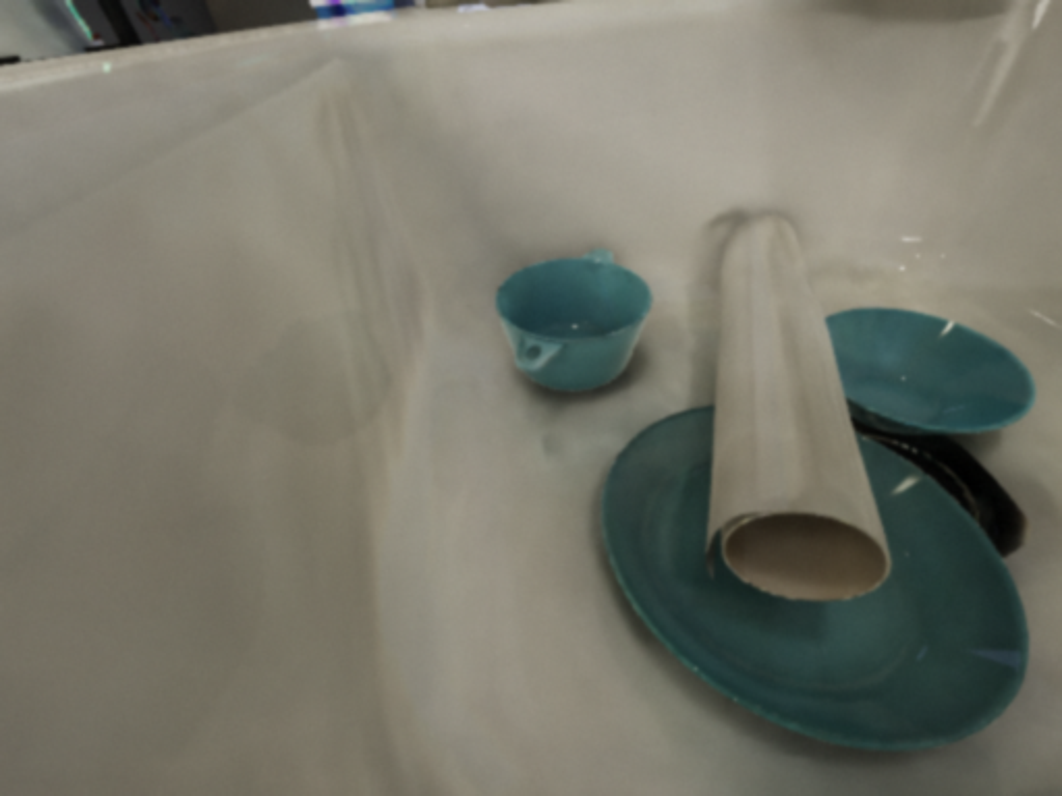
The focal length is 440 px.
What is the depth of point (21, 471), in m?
0.061
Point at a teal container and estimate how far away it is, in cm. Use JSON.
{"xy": [542, 316], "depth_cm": 32.3}
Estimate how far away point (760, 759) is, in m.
0.142
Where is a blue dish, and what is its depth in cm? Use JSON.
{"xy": [948, 390], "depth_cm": 24.9}
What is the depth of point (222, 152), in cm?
11.7
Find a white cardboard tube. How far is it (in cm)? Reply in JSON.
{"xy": [797, 504], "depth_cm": 12.6}
